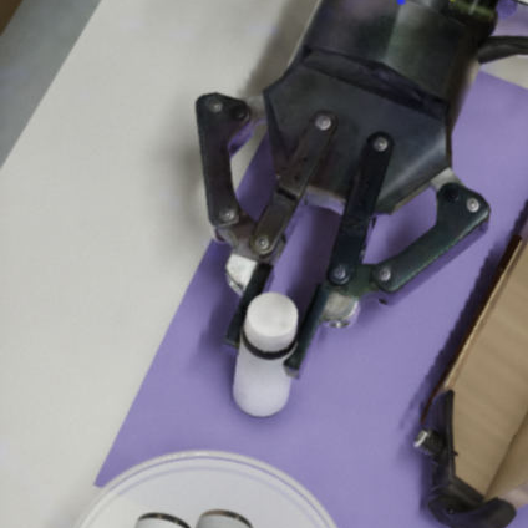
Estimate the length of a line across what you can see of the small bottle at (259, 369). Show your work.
True size ≈ 2.2 cm
Endpoints: (236, 366), (286, 373)
Size in the image = √((286 - 236)² + (373 - 366)²) = 50 px
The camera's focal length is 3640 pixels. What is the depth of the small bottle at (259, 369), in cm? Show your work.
Depth = focal length · true size / size in the image = 3640 · 2.2 / 50 = 160.2 cm
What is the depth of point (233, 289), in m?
1.58
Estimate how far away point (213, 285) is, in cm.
158.4
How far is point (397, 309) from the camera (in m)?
1.59
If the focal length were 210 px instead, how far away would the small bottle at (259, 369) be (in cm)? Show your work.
Depth = focal length · true size / size in the image = 210 · 2.2 / 50 = 9.2 cm
